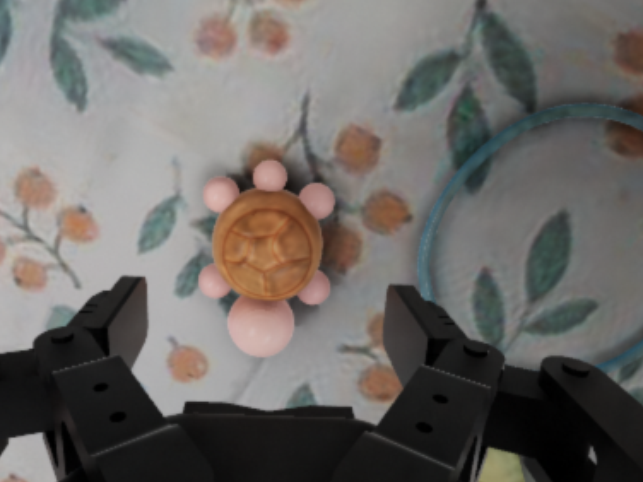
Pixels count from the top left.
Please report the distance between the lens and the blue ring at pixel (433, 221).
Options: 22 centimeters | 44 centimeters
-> 22 centimeters
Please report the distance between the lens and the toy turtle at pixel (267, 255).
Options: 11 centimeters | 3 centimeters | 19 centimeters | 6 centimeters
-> 19 centimeters
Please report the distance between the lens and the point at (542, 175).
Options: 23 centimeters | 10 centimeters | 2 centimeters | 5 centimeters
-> 23 centimeters
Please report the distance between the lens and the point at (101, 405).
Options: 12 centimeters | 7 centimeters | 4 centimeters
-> 7 centimeters
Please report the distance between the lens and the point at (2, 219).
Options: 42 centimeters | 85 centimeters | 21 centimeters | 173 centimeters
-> 21 centimeters
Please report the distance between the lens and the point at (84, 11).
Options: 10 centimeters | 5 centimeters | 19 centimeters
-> 19 centimeters
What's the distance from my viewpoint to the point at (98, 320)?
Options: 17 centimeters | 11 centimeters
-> 11 centimeters
